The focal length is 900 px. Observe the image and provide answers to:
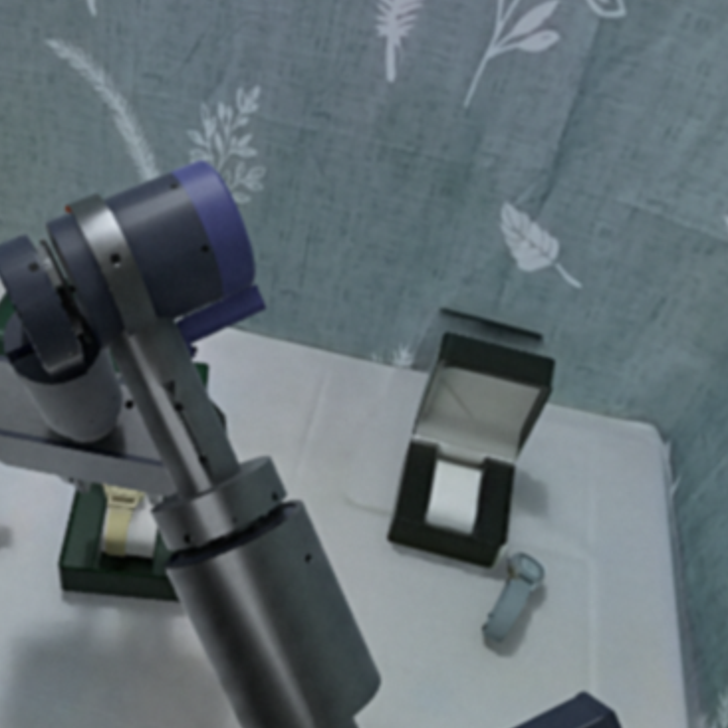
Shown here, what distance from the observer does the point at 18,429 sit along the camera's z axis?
1.668 ft

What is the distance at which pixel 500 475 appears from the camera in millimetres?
852

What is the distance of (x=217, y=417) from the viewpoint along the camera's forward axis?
404mm

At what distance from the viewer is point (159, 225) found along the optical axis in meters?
0.380

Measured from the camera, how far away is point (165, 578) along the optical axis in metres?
0.699

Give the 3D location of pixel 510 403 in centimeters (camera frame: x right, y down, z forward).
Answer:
(13.7, 4.0, 86.2)

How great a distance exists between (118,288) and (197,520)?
0.337 feet

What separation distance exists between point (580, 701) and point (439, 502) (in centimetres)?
35.5

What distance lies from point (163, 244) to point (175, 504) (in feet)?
0.365

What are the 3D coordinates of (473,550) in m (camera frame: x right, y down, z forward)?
(0.097, 0.168, 0.798)

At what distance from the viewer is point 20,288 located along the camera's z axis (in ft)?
1.186

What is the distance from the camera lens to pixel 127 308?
0.376m

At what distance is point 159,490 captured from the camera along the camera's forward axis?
573 millimetres
